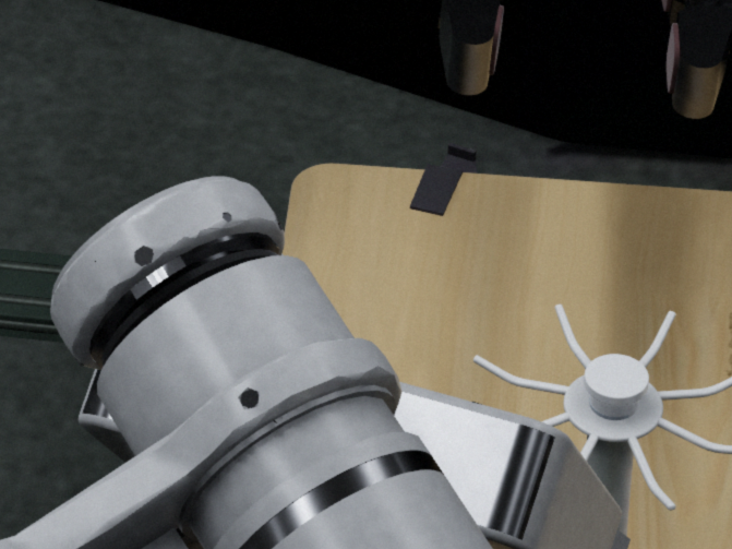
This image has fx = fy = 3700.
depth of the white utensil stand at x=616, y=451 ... 1.5 m
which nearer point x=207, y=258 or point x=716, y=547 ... Point x=207, y=258
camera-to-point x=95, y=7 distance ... 3.3 m
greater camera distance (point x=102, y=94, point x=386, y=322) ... Point x=102, y=94
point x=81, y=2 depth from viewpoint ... 3.3 m
